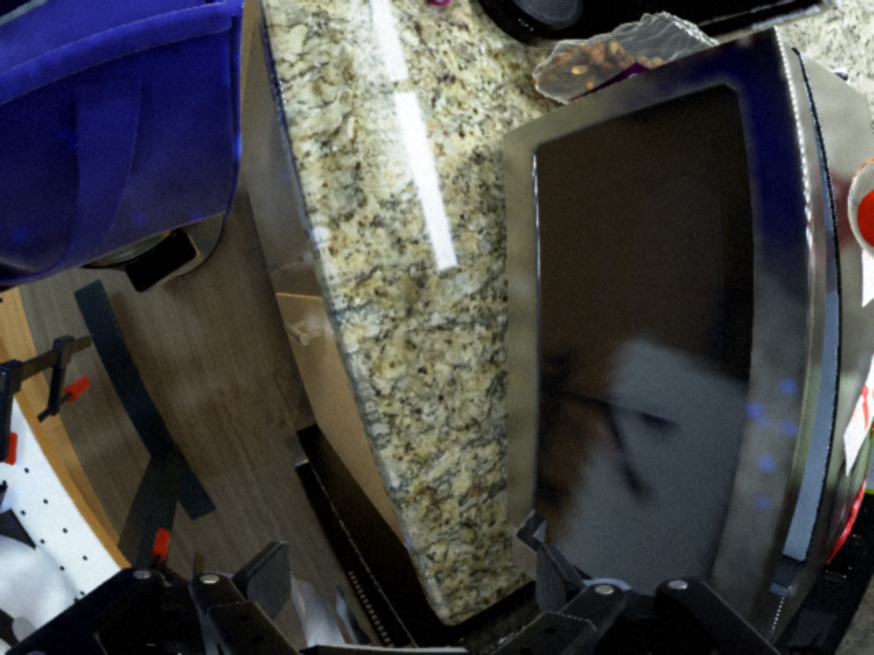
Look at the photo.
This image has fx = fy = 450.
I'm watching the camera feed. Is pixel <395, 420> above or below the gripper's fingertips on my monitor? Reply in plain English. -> Pixel <395, 420> appears above the gripper's fingertips in the picture.
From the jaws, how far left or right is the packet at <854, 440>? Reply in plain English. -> Relative to the jaws, the side-to-side position of the packet at <854, 440> is 33.9 cm to the right.
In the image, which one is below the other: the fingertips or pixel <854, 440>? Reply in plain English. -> The fingertips appear below pixel <854, 440> in the image.
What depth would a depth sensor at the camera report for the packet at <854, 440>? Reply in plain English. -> The z-distance from the camera to the packet at <854, 440> is 23.7 cm.
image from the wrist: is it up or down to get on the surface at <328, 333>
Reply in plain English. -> Going by the hand-eye camera, the hand must shift toward the surface at <328, 333> up.
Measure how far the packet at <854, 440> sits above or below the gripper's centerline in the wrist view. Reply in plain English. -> The TCP, moving up or down in the tool frame to center on the packet at <854, 440>, needs to go 0.8 cm up.
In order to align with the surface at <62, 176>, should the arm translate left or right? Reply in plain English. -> To center on the surface at <62, 176>, the arm must translate left.
